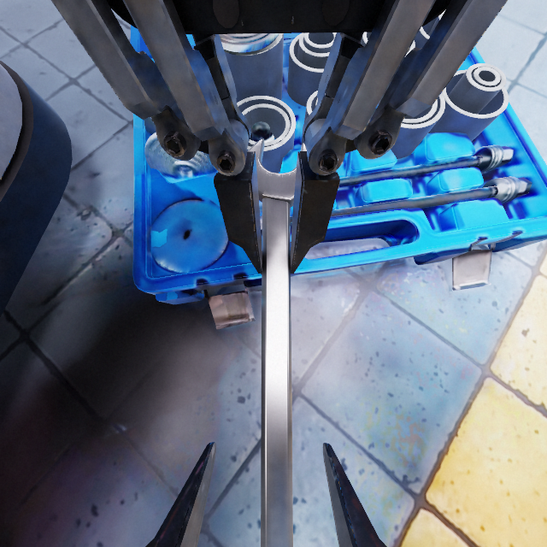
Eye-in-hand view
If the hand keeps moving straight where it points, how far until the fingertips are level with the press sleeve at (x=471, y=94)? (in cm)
Roughly 22.7 centimetres
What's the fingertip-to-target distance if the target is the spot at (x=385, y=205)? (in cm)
Roughly 25.0 centimetres
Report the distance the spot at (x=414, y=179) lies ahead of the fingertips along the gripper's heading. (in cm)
Roughly 22.5 centimetres
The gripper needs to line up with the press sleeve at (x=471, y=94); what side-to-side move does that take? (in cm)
23.6 centimetres right
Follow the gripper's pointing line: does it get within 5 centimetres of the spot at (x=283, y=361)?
Yes
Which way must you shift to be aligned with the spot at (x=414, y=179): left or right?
Right
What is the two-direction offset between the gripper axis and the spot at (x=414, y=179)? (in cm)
18.4 centimetres right, 13.6 centimetres up
